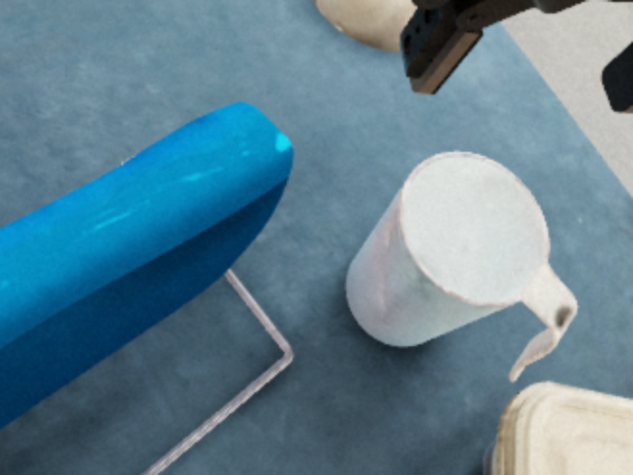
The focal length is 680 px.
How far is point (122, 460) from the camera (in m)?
0.31
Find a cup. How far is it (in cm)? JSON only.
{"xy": [455, 233], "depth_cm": 39.7}
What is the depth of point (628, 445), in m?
0.34
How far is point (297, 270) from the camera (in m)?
0.39
